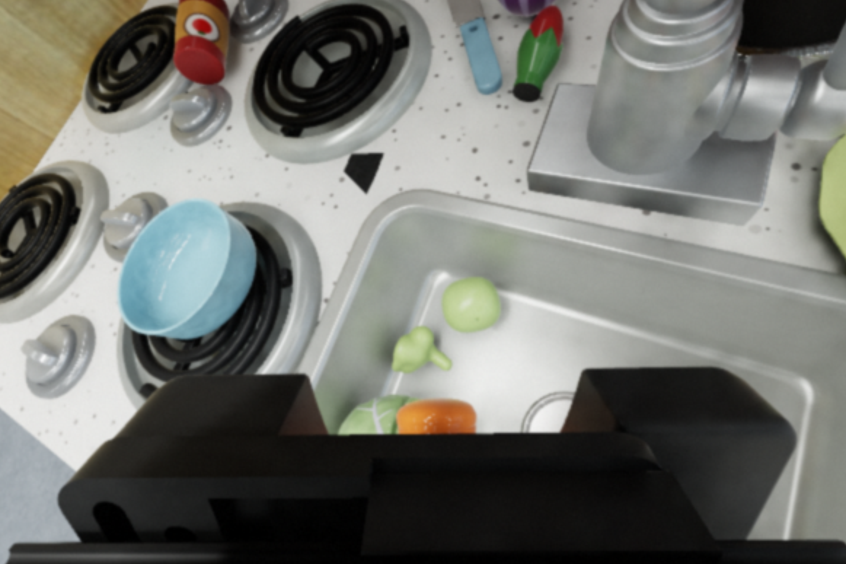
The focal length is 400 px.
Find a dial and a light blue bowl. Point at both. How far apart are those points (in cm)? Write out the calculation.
Dial: pixel (45, 360), depth ~ 24.5 cm
Light blue bowl: pixel (194, 245), depth ~ 23.0 cm
Difference in the image plane ~ 12.1 cm
Depth difference = 24.5 - 23.0 = 1.5 cm
Straight-line distance = sqrt(difference in the image plane**2 + depth difference**2) = sqrt(12.1**2 + 1.5**2) = 12.2 cm
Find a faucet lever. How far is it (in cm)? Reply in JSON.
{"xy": [829, 102], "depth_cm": 12.4}
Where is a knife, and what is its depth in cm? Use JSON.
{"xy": [485, 75], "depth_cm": 22.6}
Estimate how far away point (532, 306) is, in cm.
24.7
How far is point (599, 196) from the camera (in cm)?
18.2
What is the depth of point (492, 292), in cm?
23.1
